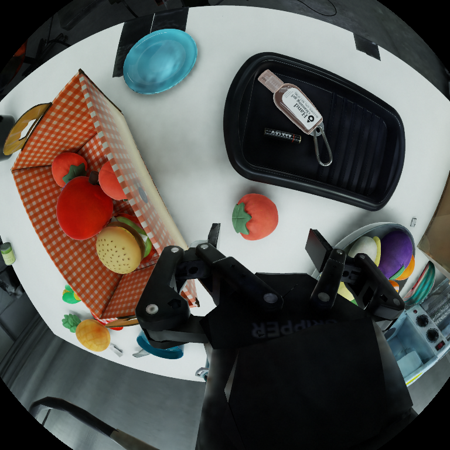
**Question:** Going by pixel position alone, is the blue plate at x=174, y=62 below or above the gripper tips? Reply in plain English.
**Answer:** In the picture, the blue plate at x=174, y=62 is above the gripper tips.

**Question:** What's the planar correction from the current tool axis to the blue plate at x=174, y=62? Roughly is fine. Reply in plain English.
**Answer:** In the gripper's own frame, pointing the fingers straight at the blue plate at x=174, y=62 calls for a shift of 4 in left and 7 in up.

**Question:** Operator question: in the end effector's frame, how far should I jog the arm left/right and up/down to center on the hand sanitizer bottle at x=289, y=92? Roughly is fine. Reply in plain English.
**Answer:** To line the gripper up with the hand sanitizer bottle at x=289, y=92 in its own frame, it should move 1 in right and 6 in up.

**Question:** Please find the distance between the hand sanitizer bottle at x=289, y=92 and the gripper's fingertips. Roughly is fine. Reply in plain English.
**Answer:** The straight-line distance between the gripper tips and the hand sanitizer bottle at x=289, y=92 is 6 in.

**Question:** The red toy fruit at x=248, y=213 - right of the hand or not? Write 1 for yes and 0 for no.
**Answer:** 0

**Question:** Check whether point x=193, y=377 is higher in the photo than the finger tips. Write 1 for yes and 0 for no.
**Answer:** 0.

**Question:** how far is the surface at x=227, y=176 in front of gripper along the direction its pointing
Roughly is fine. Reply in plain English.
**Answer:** Ignoring sideways offset, the surface at x=227, y=176 is ahead of the fingertips along the approach axis by 3 in.

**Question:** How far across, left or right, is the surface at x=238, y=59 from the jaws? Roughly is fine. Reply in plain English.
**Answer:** Seen from the wrist camera, the surface at x=238, y=59 is offset from the fingertips by 1 in left.

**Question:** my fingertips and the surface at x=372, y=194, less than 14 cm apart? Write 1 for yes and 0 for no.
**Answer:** 0

